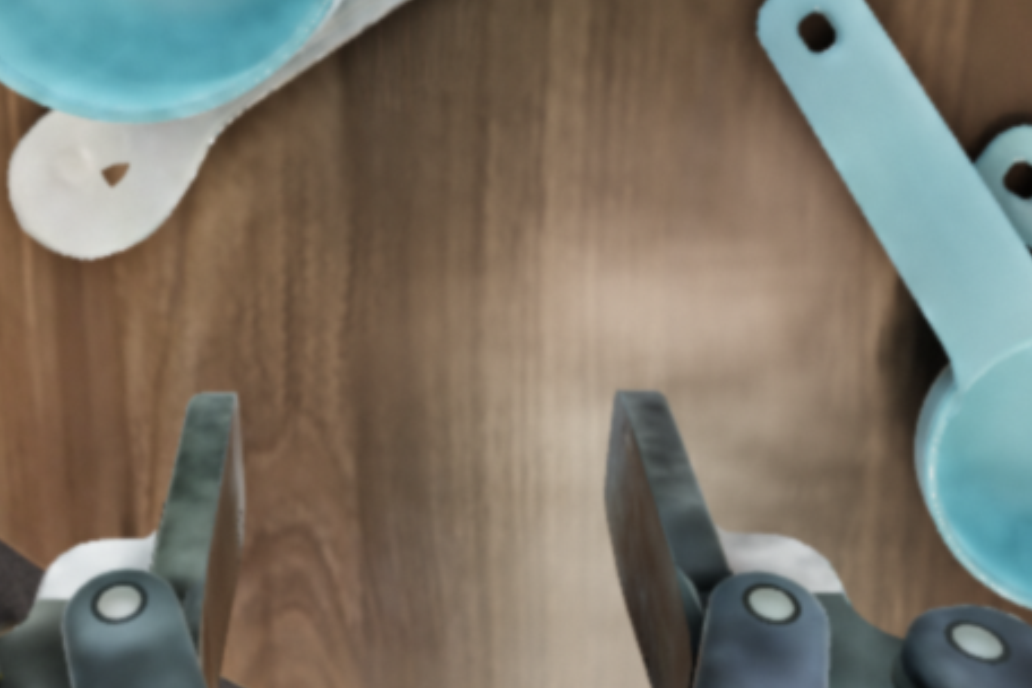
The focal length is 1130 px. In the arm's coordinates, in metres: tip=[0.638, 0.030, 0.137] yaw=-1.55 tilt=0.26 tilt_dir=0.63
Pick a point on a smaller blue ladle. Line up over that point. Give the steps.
Smaller blue ladle: pixel (990, 426)
Going straight down, the gripper lands at: (475, 246)
Gap right in the image ~ 0.118 m
Gap up in the image ~ -0.036 m
Image right, in the arm's axes = (cos(yaw), sin(yaw)) = (cos(-1.55), sin(-1.55)) = (0.021, -1.000)
Image up, in the arm's axes = (-sin(yaw), cos(yaw)) = (1.000, 0.021)
Move = gap right * image right + gap up * image up = 0.118 * (0.021, -1.000) + (-0.036) * (1.000, 0.021) = (-0.034, -0.119) m
Goal = tip + move = (0.638, 0.030) + (-0.034, -0.119) = (0.604, -0.089) m
Length of the move = sqrt((-0.034)**2 + (-0.119)**2) = 0.124 m
Lined up before the move (within 0.02 m)? 0.124 >= 0.02, so no
